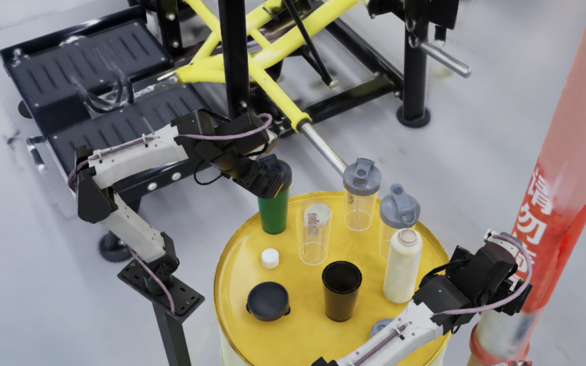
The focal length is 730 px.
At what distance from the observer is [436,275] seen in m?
1.202

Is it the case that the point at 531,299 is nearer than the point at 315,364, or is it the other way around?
the point at 315,364

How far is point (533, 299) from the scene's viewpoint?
58.47 inches

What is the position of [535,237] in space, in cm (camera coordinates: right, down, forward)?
(45.2, 10.2, 135.5)

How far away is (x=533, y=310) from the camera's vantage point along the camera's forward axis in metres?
1.520

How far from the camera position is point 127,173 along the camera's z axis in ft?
4.545

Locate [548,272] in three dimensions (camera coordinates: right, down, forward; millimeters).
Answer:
(499, 175, 1418)

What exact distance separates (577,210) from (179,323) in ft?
3.337

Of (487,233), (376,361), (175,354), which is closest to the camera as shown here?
(376,361)

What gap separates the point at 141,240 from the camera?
1.542 m

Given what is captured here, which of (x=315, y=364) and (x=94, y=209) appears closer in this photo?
(x=315, y=364)

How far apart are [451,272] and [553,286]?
10.49 inches

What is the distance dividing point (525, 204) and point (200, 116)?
0.631 metres

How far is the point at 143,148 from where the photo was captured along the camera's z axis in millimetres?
1363

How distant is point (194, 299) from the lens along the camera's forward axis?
1.681 m

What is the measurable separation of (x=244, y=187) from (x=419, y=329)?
52.0 centimetres

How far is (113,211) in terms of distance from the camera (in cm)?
143.8

